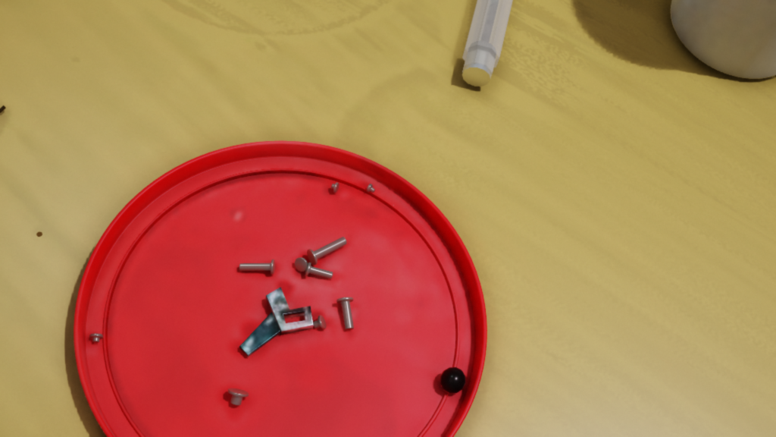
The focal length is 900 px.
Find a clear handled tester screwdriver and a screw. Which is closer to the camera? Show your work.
Clear handled tester screwdriver: at (477, 54), depth ≈ 32.0 cm
Screw: at (327, 249), depth ≈ 28.1 cm
Comparison: 28.1 < 32.0
Closer: screw
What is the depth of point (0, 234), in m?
0.276
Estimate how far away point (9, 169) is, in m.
0.287
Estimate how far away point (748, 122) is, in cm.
33.7
